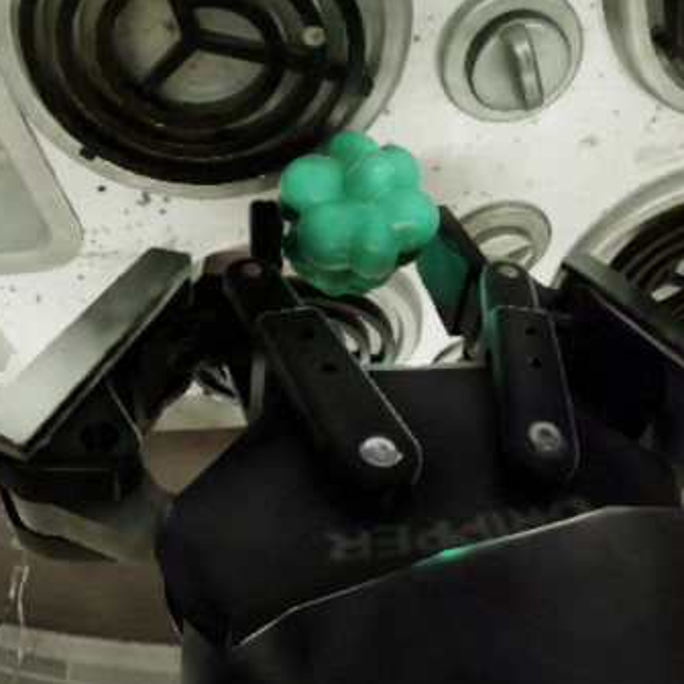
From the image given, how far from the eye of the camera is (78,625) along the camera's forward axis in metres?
0.309

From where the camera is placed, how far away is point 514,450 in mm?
83

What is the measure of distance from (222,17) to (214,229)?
96 mm

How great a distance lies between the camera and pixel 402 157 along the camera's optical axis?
0.488 ft

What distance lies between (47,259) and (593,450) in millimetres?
226

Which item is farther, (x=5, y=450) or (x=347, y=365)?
(x=347, y=365)

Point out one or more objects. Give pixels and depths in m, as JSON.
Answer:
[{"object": "stove knob", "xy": [511, 60], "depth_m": 0.159}]

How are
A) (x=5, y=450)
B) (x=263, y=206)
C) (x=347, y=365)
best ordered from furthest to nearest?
(x=263, y=206) > (x=347, y=365) > (x=5, y=450)

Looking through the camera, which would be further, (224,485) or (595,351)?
(595,351)

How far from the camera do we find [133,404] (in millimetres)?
103

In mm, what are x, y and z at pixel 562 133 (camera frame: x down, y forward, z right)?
(-74, 208, 88)

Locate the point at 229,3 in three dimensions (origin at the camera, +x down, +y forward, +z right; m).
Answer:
(-0.089, 0.134, -0.028)

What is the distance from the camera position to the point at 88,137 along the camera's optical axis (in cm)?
16.4

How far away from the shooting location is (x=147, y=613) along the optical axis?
31.4 cm

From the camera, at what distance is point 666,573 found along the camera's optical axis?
4.3 centimetres

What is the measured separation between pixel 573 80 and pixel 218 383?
0.732ft

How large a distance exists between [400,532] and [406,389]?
0.029m

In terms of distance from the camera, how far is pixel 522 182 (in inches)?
8.91
